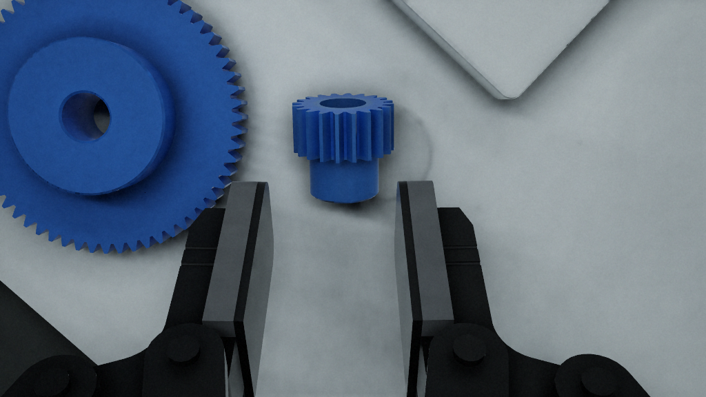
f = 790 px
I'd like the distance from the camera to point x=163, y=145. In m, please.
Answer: 0.168 meters
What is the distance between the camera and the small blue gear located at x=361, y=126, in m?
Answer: 0.164 meters
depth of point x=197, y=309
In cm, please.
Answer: 13.2 centimeters
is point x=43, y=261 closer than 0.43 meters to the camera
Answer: Yes
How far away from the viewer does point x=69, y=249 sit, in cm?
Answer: 18.9 centimeters
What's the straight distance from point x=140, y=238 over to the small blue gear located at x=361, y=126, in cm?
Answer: 5.7 centimeters
